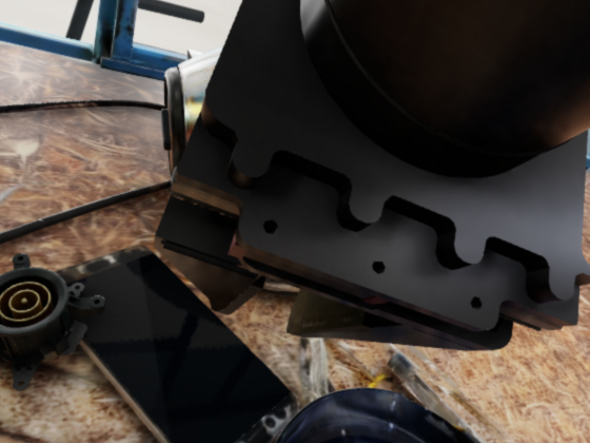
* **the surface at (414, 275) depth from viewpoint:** 79 mm
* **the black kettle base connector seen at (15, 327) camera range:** 203 mm
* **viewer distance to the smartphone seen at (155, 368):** 227 mm
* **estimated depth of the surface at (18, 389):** 200 mm
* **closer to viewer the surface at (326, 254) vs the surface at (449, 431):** The surface at (326, 254)
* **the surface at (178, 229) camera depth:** 86 mm
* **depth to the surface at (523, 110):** 60 mm
